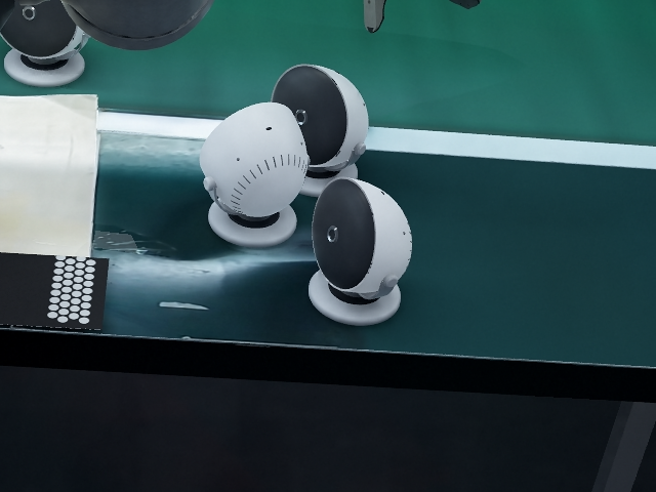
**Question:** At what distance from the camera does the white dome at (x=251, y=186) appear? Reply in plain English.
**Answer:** 156 centimeters from the camera.

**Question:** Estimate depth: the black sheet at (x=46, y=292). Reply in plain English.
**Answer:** 152 centimeters or so.

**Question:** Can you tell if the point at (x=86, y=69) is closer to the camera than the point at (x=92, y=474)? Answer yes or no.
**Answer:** Yes.

